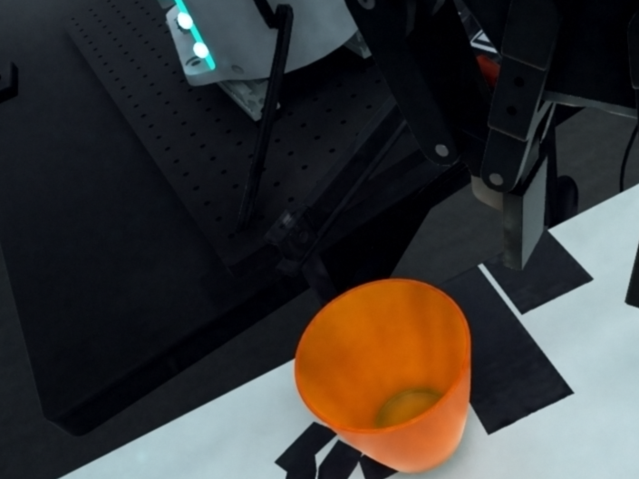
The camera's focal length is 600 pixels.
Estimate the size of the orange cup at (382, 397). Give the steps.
Real size ≈ 8.3 cm
Endpoints: (382, 280), (382, 463)
Apparent size = 463 - 280 = 183 px
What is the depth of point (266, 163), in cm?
47.9
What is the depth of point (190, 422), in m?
0.36
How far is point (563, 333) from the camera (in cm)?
33.7
